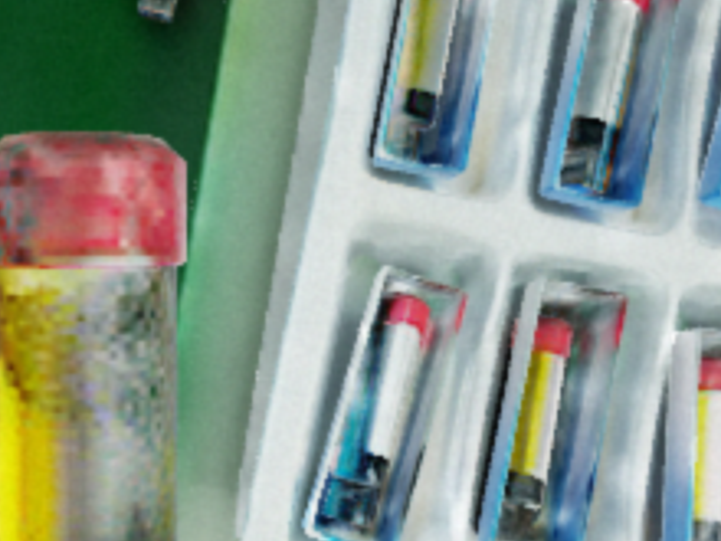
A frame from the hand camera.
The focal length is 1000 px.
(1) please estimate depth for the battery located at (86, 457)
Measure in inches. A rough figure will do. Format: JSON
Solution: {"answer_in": 3}
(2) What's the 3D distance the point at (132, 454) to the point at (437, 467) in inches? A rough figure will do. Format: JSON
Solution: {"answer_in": 9}
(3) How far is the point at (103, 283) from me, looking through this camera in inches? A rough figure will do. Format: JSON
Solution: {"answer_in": 3}
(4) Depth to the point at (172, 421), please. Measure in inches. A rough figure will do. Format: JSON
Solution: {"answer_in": 3}
